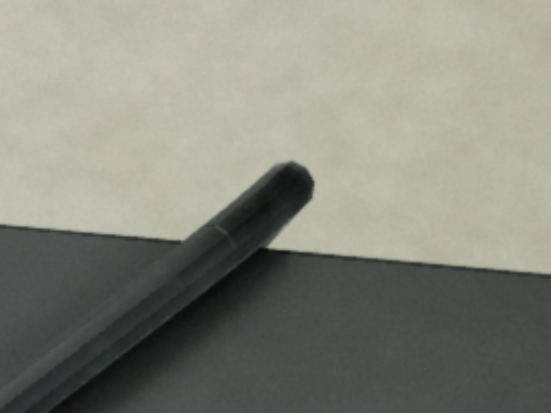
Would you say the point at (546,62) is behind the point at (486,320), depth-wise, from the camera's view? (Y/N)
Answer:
Y
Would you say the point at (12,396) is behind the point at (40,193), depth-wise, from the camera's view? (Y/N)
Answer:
N
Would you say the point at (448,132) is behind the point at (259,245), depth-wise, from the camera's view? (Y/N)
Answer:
Y
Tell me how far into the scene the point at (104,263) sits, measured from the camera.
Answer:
Somewhere near 57.1 centimeters.
